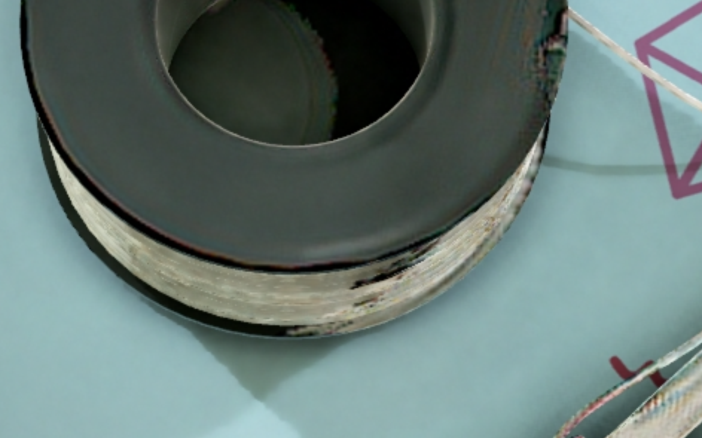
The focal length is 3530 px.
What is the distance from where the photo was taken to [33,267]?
59.1 cm

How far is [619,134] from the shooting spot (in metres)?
0.601

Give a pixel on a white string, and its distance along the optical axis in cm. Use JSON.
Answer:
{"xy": [683, 94], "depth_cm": 58.6}

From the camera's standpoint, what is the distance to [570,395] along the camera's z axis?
58.6 cm

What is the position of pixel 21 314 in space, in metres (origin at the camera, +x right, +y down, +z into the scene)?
(-0.055, 0.016, 0.589)

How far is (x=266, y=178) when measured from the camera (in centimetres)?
55.5

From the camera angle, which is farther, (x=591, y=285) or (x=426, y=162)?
(x=591, y=285)

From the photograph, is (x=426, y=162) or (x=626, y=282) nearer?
(x=426, y=162)

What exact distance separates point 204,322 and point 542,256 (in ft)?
0.190

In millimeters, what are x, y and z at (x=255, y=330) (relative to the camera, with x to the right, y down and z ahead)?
(-16, 19, 586)

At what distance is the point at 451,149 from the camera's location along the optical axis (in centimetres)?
55.7

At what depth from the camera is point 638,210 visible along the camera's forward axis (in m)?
0.597

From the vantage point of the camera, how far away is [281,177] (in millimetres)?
555

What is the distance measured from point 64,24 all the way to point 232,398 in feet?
0.230

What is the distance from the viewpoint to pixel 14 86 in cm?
60.1

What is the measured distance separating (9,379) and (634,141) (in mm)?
113

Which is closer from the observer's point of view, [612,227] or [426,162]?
[426,162]
